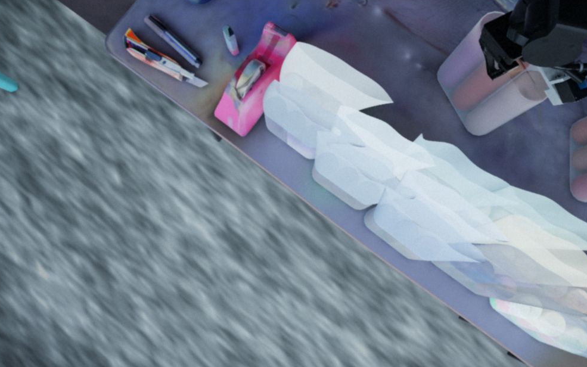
Q: Is pixel (166, 70) out past 1000 mm from the camera?
A: No B: Yes
A: A
Q: Is the translucent plastic pack at (414, 239) in excess of 1200 mm from the lens?
A: No B: Yes
A: A
Q: distance from the translucent plastic pack at (414, 239) to pixel (168, 65)?
A: 538 mm B: 168 mm C: 301 mm
A: A
Q: How far from the camera would you say pixel (559, 91) is?
A: 614 mm B: 159 mm C: 312 mm
A: A
Q: Need the farther of pixel (269, 28) and pixel (520, 24) from the camera.
A: pixel (269, 28) B: pixel (520, 24)
A: A
Q: Depth estimate for pixel (484, 40), please.
A: 454 mm B: 653 mm
A: B
Q: Tell me the distance from the viewpoint to pixel (226, 28).
A: 1413 mm B: 810 mm
A: B
Q: From this vantage point, how far off is pixel (168, 65)?
A: 1798 mm B: 866 mm C: 1248 mm
A: B
